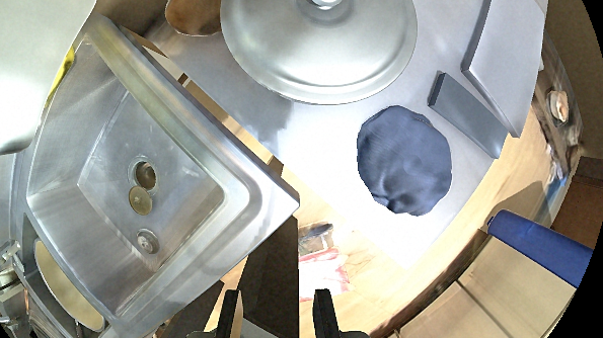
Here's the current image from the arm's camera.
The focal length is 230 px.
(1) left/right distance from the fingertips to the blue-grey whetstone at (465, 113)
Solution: right by 24.8 cm
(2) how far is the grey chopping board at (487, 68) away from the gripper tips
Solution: approx. 37.7 cm
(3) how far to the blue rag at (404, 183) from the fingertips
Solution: approx. 22.2 cm
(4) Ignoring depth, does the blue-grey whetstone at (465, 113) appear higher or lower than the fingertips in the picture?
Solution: higher
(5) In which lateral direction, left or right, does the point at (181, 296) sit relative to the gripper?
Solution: left
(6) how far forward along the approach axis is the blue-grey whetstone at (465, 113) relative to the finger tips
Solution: approx. 15.1 cm
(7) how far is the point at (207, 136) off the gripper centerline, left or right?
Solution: left by 8.9 cm
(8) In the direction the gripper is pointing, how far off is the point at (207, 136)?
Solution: approx. 19.1 cm
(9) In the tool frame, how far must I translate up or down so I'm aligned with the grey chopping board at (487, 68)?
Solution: up by 16.6 cm
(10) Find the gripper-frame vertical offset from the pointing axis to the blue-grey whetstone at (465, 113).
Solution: up by 9.6 cm
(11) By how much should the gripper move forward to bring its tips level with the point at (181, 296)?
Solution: approx. 17.4 cm
